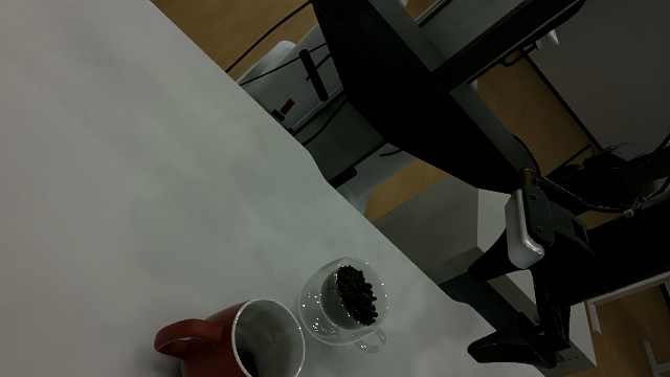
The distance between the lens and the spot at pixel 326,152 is 1.190m.
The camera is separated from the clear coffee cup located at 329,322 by 0.537m.
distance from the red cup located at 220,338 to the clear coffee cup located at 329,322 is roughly 0.158m
